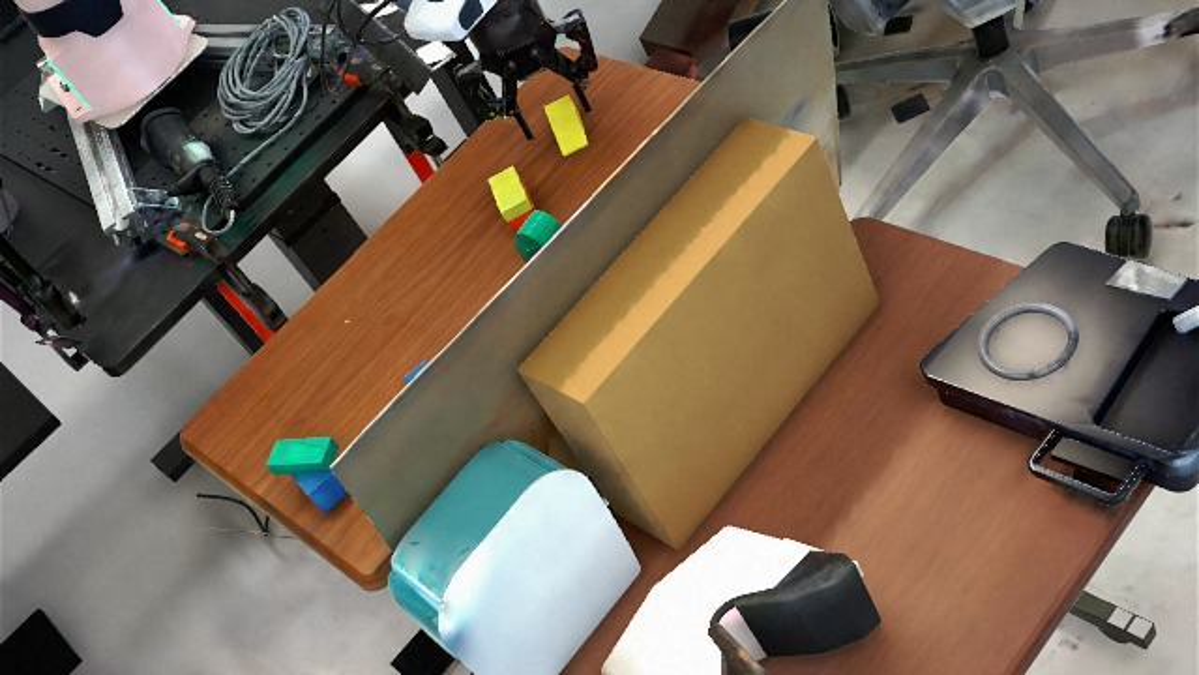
What distance separates the white teal box at <523, 537> from the camera? I need it in millimeters. Leave out the unit. 1115
between the carton at <725, 291> and the grey chair which is further from camera grey chair
How long is the carton at <725, 291> in actual size? I need it in millimeters. Leave out the unit. 327
